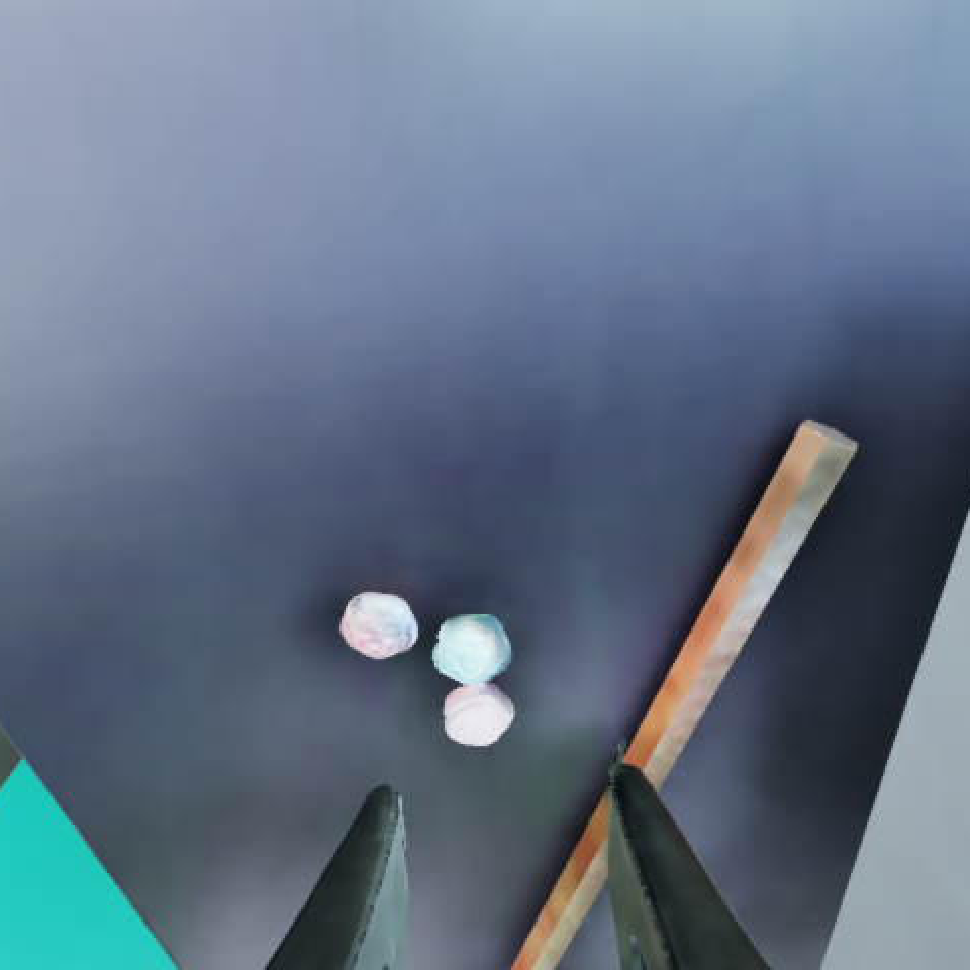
How far are the gripper fingertips from the pencil @ (710, 643)? Report lengths in centimeters. Reply in plain English. Answer: About 3.6 cm straight-line.
Within 5 cm, is the end effector aimed at point (712, 376)? Answer: No
What is the depth value of the rose bead @ (488, 714)? Report lengths in centimeters. Reply in plain English. Answer: About 9.7 cm from the camera.
In the image from the wrist camera, what shift lines the gripper up on the rose bead @ (488, 714)? Report lengths in centimeters. Reply in plain English. Answer: Move the gripper 0.2 cm to the left and 1.1 cm up.
How far to the side of the end effector does point (205, 116) lie? Report lengths in centimeters. Reply in plain English. Answer: About 2.8 cm to the left, I think.
how much further forward from the jaw tips to point (712, 376)
Report lengths in centimeters. Reply in plain English. Answer: Estimated 1.5 cm.
Robot, how far up or down in your own frame do you need to shift to line up with point (205, 116)? Report lengths in centimeters. Reply in plain English. Answer: Should be 8.5 cm up.
